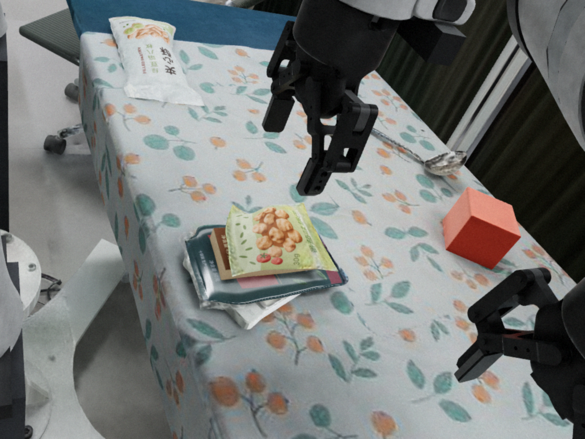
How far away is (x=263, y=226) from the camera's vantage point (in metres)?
0.531

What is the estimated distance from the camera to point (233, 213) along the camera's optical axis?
1.780 ft

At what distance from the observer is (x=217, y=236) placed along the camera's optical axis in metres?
0.546

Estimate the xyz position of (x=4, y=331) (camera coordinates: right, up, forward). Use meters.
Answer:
(-0.222, -0.086, 0.406)

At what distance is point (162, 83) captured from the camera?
0.786 m

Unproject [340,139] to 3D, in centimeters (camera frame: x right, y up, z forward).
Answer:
(3.7, 6.1, 39.8)

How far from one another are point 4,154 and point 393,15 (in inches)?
27.02

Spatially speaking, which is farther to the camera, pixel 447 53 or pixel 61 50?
pixel 61 50

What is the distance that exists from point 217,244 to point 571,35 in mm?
401

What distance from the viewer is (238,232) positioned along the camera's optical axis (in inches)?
20.67

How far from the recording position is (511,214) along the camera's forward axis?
0.737m

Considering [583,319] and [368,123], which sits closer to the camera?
[583,319]

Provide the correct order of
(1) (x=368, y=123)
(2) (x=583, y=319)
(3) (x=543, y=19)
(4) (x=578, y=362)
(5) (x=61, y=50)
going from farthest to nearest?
1. (5) (x=61, y=50)
2. (1) (x=368, y=123)
3. (4) (x=578, y=362)
4. (2) (x=583, y=319)
5. (3) (x=543, y=19)

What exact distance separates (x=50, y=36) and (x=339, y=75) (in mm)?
1191

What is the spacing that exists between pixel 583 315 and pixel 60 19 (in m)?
1.494

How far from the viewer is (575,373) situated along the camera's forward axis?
1.013ft

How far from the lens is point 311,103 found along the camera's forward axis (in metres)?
0.423

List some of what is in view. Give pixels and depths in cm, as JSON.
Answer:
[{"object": "white snack bag", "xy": [145, 82], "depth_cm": 77.8}, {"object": "silver ladle", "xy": [456, 158], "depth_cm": 89.7}, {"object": "orange red cube", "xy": [495, 222], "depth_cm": 70.7}, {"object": "green yellow snack bag", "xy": [259, 244], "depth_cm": 51.9}]
